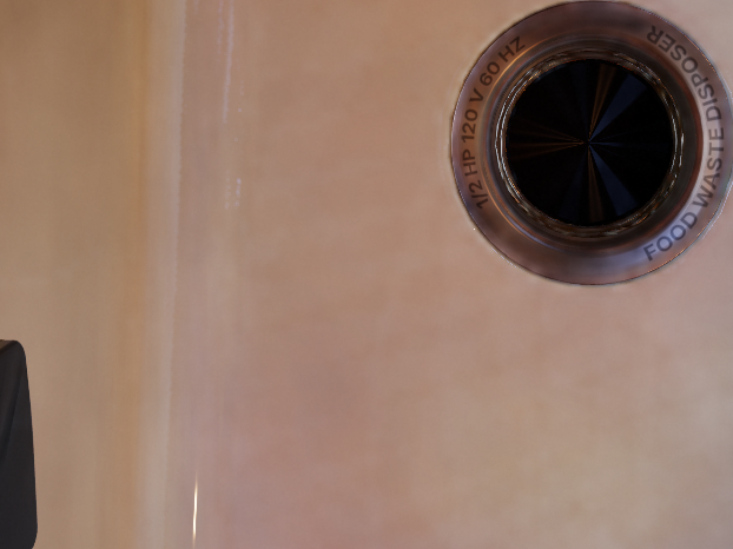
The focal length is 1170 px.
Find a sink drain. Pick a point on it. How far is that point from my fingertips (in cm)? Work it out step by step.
Where the fingertips would meet: at (468, 401), depth ≈ 12.9 cm
Sink drain: at (645, 143), depth ≈ 51.9 cm
Ahead = object depth - fingertip depth = 51.9 - 12.9 = 39.0 cm
Right of the fingertips ≈ 7.0 cm
Down from the fingertips ≈ -6.2 cm
Distance = sqrt(ahead^2 + right^2 + down^2) = sqrt(39.0^2 + 7.0^2 + (-6.2)^2) = 40.1 cm
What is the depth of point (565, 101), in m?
0.521
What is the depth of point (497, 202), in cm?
48.0
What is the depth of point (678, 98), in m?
0.504
